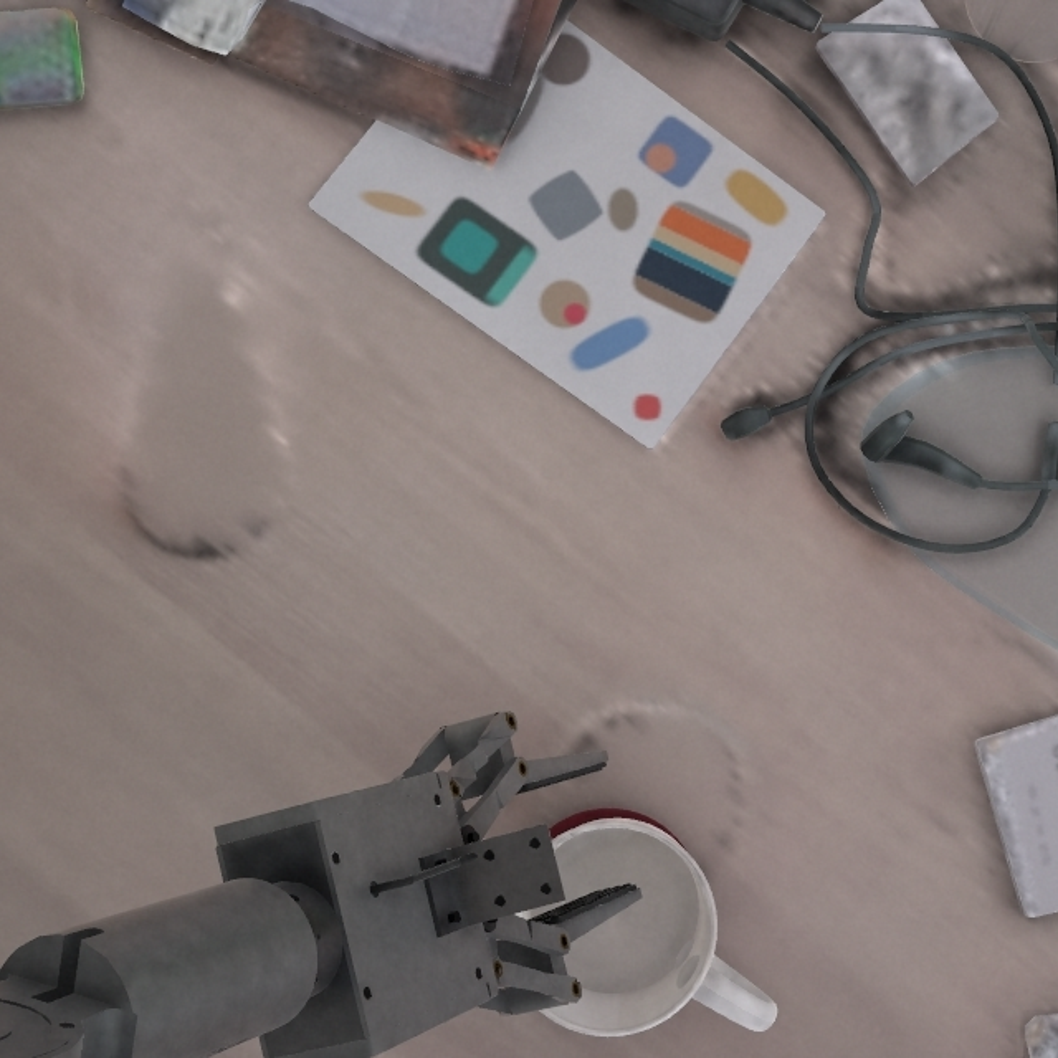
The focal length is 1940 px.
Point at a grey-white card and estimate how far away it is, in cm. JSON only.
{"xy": [876, 76], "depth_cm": 95.5}
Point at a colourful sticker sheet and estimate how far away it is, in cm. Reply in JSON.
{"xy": [597, 262], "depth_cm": 93.7}
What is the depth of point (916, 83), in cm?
95.7
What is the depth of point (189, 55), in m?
0.930
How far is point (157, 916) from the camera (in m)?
0.535
